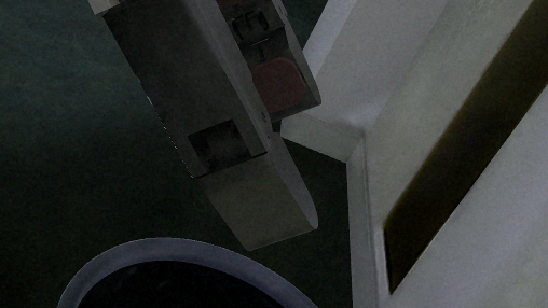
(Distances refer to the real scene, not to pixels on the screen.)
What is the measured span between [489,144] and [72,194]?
58.7cm

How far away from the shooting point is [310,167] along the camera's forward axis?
1.444 metres

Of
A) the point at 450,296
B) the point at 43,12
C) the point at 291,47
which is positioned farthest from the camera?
the point at 43,12

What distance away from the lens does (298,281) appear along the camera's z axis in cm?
117.4

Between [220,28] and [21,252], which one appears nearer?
[220,28]

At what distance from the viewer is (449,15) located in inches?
50.74

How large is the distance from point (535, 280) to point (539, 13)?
1.228 feet

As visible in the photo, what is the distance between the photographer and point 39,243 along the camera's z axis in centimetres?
101.8

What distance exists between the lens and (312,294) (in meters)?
1.164

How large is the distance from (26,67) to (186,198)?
37.1 cm

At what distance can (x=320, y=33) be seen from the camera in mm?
1521

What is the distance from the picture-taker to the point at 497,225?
2.823 ft

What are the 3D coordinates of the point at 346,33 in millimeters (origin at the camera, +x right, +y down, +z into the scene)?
(130, -215, 1368)

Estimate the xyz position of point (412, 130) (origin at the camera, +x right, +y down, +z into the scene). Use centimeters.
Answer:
(22.5, -3.8, 124.4)

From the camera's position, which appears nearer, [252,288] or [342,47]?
[252,288]

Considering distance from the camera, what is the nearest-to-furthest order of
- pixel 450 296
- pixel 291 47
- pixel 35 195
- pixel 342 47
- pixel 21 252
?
pixel 291 47 < pixel 450 296 < pixel 21 252 < pixel 35 195 < pixel 342 47

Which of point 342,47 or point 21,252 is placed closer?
point 21,252

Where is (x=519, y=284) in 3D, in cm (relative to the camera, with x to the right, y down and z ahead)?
(24.7, 13.2, 77.3)

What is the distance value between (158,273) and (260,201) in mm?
427

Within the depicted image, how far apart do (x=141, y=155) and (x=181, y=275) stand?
1.778 feet

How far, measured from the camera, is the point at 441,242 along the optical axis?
0.982 meters

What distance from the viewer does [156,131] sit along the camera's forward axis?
4.356ft

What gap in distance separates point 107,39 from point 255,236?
123.0 centimetres
